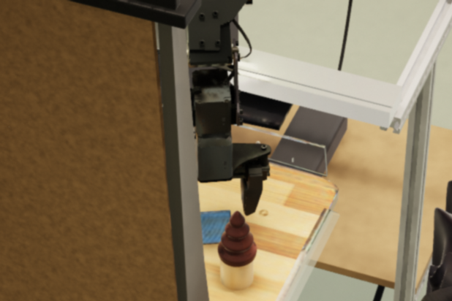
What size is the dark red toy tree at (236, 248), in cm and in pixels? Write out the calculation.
Physical span ≈ 3.9 cm
Opposite edges: (227, 223), (243, 265)
Apparent span = √((243 - 227)² + (265 - 223)²) = 45 px
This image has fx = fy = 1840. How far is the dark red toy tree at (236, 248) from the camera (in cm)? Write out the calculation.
Depth = focal length × physical span / apparent span = 1840 × 3.9 / 45 = 159.5 cm
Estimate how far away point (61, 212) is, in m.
1.446
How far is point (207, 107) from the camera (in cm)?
149.0
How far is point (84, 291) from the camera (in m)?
1.502
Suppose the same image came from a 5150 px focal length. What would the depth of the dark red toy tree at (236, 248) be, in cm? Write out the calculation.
Depth = focal length × physical span / apparent span = 5150 × 3.9 / 45 = 446.3 cm
